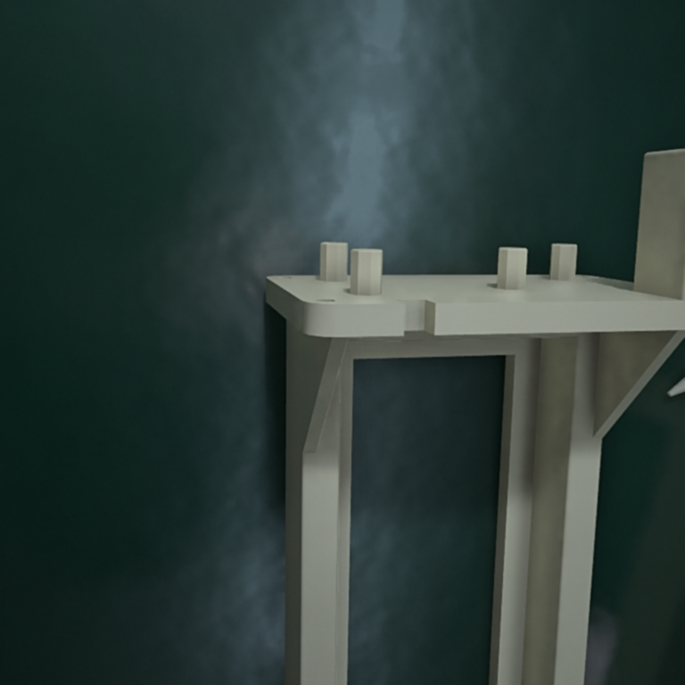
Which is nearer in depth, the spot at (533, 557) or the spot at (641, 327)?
The spot at (641, 327) is closest.

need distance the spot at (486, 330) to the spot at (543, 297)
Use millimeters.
12mm or so.

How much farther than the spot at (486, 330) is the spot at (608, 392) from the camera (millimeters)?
Depth difference is 29mm.

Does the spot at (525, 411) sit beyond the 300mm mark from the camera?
No

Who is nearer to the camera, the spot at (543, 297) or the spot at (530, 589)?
The spot at (543, 297) is nearer the lens.

